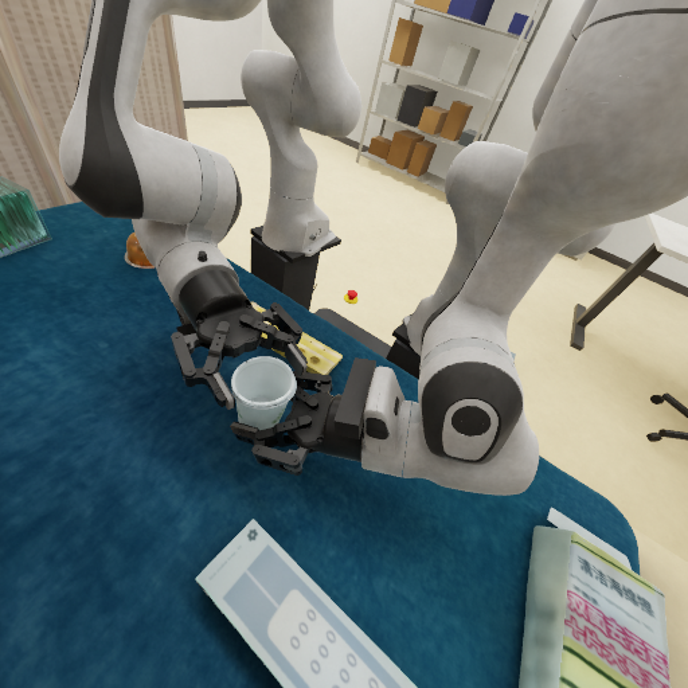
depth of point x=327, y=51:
562mm
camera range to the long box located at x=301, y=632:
307mm
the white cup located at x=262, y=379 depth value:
422mm
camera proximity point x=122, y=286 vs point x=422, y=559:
Point x=422, y=559
